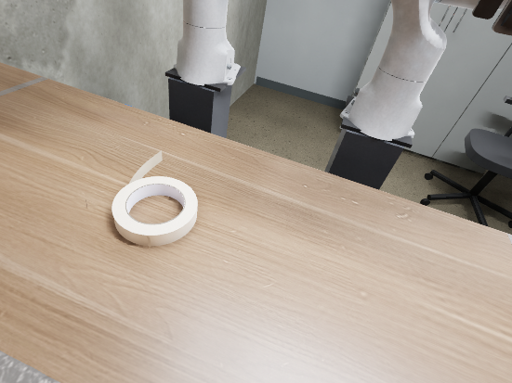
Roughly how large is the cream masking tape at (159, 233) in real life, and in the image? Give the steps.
Real span: about 11.3 cm
Edge pixels: (112, 210), (196, 210)
Span in the image = 196 - 112 = 84 px
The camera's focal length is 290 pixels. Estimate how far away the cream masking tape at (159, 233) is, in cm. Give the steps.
Distance = focal length * real span / span in the image = 290 * 11.3 / 84 = 39.0 cm
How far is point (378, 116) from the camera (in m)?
0.673
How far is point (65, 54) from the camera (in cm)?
97.2
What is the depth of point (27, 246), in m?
0.358
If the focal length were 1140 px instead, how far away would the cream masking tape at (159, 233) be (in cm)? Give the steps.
Distance = focal length * real span / span in the image = 1140 * 11.3 / 84 = 153.4 cm
